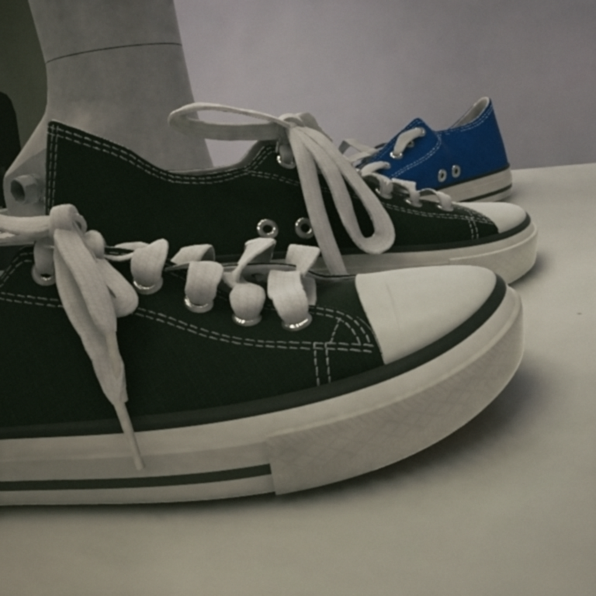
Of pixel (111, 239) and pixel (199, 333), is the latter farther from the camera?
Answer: nope
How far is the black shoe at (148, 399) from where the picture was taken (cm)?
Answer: Depth: 16.9 centimetres.
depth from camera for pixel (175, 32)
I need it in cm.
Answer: Somewhere near 48.1 centimetres.
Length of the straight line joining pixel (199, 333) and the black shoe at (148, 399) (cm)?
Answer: Straight line: 2.4 centimetres.
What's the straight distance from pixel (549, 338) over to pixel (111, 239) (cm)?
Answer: Roughly 17.4 centimetres in a straight line.
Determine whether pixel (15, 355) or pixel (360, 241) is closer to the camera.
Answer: Pixel (15, 355) is the nearer one.
